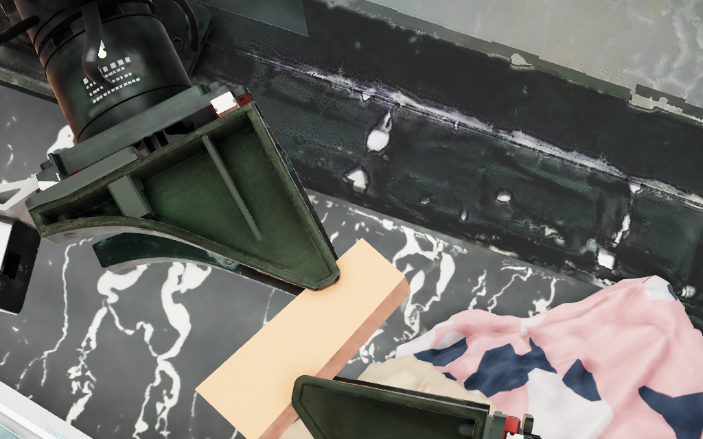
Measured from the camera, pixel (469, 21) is 85.7 cm away.
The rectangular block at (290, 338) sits 51.6 cm from the camera.
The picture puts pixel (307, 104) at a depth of 84.0 cm.
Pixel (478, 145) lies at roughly 83.1 cm from the camera.
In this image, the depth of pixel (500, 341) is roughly 77.4 cm.
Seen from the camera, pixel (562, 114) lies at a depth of 83.5 cm.
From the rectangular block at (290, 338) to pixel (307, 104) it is 34.7 cm.
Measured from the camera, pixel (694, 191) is 81.7 cm away.
